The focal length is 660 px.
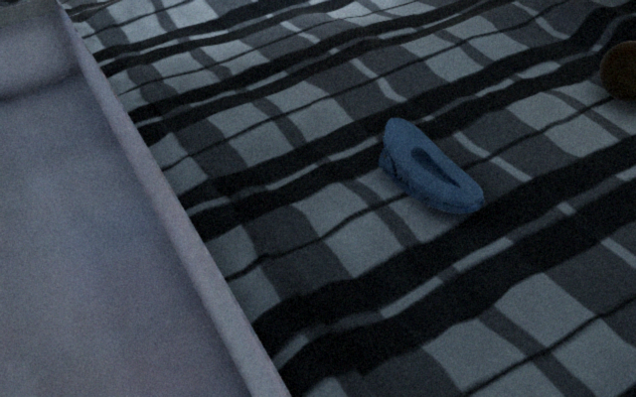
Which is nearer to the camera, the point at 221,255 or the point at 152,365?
the point at 152,365

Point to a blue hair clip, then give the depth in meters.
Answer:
(420, 178), 0.186 meters

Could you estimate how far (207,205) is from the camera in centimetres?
19.5

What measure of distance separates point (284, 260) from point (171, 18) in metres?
0.179

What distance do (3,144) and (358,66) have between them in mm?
133

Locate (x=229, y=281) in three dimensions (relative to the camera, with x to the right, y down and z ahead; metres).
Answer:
(-0.023, 0.022, 0.173)

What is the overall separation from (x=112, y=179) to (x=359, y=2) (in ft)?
0.520

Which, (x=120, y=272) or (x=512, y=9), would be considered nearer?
(x=120, y=272)

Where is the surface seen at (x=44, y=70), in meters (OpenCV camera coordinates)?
(-0.110, -0.051, 0.265)

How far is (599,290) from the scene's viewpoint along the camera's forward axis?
0.524 feet

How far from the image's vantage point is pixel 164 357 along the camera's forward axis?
0.502ft

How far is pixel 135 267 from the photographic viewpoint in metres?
0.178

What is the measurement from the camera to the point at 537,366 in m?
0.144

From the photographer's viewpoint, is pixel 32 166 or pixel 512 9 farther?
pixel 512 9

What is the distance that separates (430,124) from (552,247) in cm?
6.7

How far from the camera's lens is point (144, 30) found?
305 millimetres

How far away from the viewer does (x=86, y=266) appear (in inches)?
7.12

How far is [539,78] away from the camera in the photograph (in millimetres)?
238
